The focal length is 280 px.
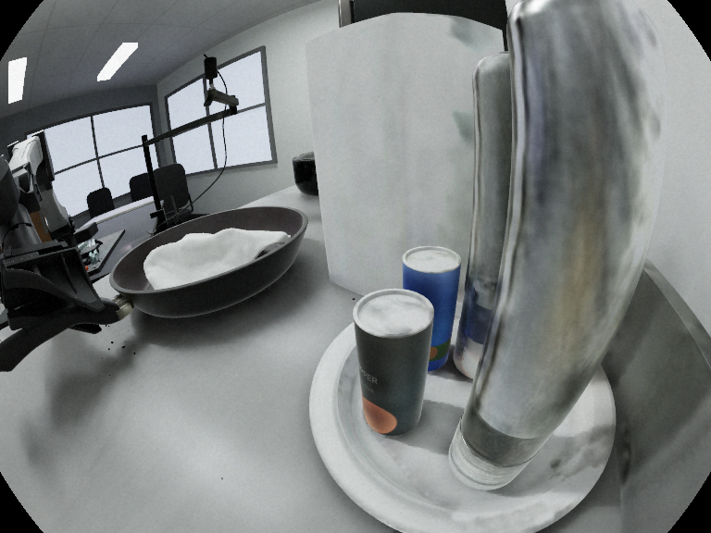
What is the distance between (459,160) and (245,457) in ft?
0.91

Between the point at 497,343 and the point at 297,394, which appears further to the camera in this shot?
the point at 297,394

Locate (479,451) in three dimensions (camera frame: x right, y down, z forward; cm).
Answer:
(5.8, 8.6, 10.4)

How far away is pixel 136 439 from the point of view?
146mm

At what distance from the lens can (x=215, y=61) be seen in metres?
0.46

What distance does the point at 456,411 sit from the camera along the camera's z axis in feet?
0.56

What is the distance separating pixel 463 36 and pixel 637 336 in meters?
0.27

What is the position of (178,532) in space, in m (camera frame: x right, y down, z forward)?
(-0.106, 0.159, 0.090)

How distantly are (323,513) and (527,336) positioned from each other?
0.469 ft

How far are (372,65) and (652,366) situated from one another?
0.30m

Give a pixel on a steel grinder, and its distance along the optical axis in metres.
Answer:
[555,253], 0.058 metres

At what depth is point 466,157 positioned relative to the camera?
0.709 ft

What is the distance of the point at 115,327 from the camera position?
0.28m

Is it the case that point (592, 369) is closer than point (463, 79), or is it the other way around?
point (592, 369)

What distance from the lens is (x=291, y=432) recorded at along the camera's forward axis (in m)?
0.17

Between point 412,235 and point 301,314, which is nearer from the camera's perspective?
point 412,235

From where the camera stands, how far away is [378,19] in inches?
6.71

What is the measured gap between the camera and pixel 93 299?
0.20 m

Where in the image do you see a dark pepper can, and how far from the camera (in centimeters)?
(396, 350), 12.2 centimeters
